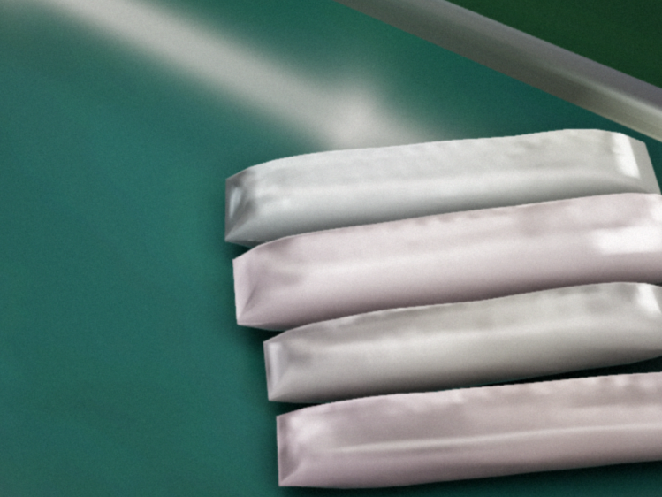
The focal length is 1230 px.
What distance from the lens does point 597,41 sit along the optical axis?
0.343 meters

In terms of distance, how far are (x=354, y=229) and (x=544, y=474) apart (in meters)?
0.066

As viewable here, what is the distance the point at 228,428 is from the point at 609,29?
16.4 centimetres

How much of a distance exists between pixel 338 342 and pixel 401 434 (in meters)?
0.024

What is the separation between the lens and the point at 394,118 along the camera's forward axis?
12.74 inches

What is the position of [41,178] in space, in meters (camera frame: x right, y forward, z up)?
(-0.076, 0.319, 0.018)

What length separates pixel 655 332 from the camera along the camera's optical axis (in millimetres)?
255

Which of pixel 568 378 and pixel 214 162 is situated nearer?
pixel 568 378

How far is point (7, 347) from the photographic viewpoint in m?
0.282

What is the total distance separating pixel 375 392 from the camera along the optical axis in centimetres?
25.6

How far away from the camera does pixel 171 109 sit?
0.333 metres

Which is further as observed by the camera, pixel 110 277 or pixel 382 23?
pixel 382 23

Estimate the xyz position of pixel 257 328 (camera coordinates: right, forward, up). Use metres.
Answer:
(-0.017, 0.280, -0.018)

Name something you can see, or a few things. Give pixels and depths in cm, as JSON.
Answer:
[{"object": "grey packet", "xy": [520, 352], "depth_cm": 25.3}]

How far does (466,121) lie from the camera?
32.1cm

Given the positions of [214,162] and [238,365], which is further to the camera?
[214,162]

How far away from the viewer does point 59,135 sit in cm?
33.0

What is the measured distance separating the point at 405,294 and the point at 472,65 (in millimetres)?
95
